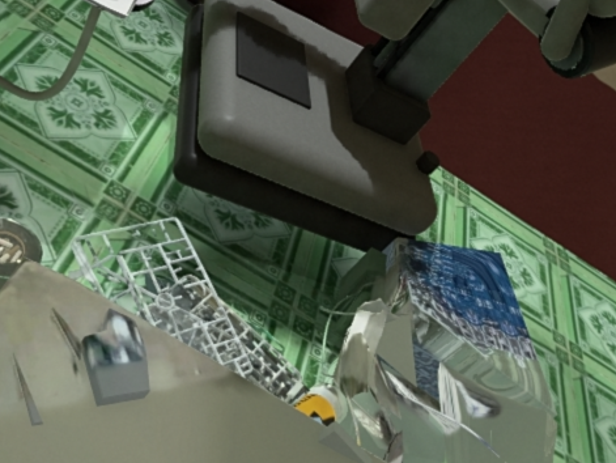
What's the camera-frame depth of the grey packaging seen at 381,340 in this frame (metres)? 1.24
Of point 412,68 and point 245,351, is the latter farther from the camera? No.
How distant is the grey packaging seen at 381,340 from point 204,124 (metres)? 0.45
